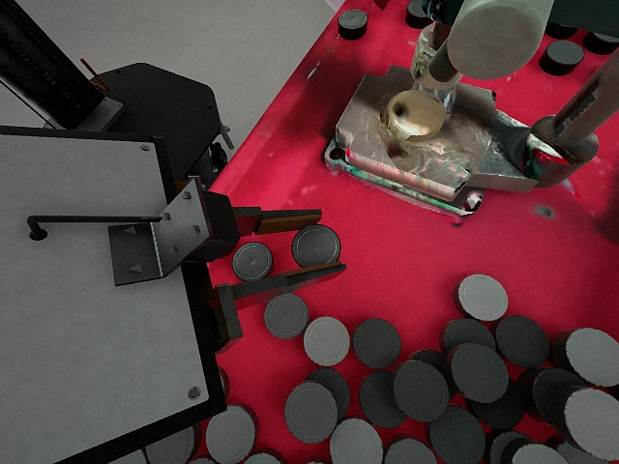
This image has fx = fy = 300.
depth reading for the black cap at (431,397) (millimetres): 186
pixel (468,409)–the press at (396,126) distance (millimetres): 217
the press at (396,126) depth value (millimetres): 249
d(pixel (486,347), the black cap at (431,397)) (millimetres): 48
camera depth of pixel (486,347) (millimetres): 193
